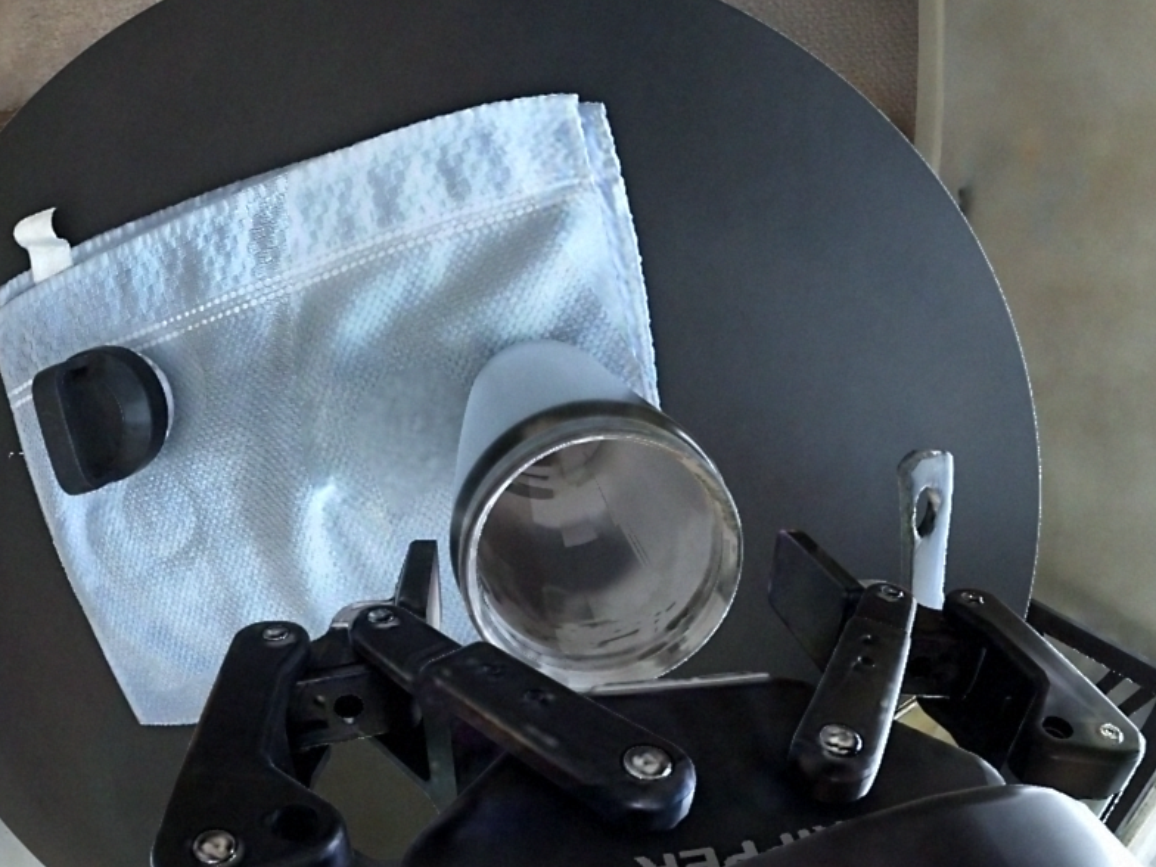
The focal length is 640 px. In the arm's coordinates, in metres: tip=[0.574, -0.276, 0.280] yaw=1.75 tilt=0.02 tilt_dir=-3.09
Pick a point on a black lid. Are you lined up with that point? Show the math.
Black lid: at (96, 420)
Where the gripper would land: (543, 411)
Offset right in the image ≈ -0.246 m
Offset up in the image ≈ 0.011 m
Image right, in the arm's axes = (cos(yaw), sin(yaw)) = (cos(1.75), sin(1.75)) = (-0.178, 0.984)
Image up, in the arm's axes = (-sin(yaw), cos(yaw)) = (-0.984, -0.178)
Move = offset right * image right + offset up * image up = -0.246 * (-0.178, 0.984) + 0.011 * (-0.984, -0.178) = (0.033, -0.244) m
New position = tip + move = (0.574, -0.276) + (0.033, -0.244) = (0.607, -0.520) m
Length of the move = sqrt(0.033^2 + (-0.244)^2) = 0.246 m
Lined up (within 0.02 m)? 0.246 >= 0.02, so no
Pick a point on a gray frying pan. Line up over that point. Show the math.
Gray frying pan: at (934, 531)
Where the gripper would land: (543, 411)
Offset right in the image ≈ 0.212 m
Offset up in the image ≈ -0.049 m
Image right, in the arm's axes = (cos(yaw), sin(yaw)) = (cos(1.75), sin(1.75)) = (-0.178, 0.984)
Image up, in the arm's axes = (-sin(yaw), cos(yaw)) = (-0.984, -0.178)
Move = offset right * image right + offset up * image up = 0.212 * (-0.178, 0.984) + (-0.049) * (-0.984, -0.178) = (0.010, 0.217) m
New position = tip + move = (0.574, -0.276) + (0.010, 0.217) = (0.584, -0.059) m
Length of the move = sqrt(0.010^2 + 0.217^2) = 0.217 m
Lined up before moving (within 0.02 m)? 0.217 >= 0.02, so no
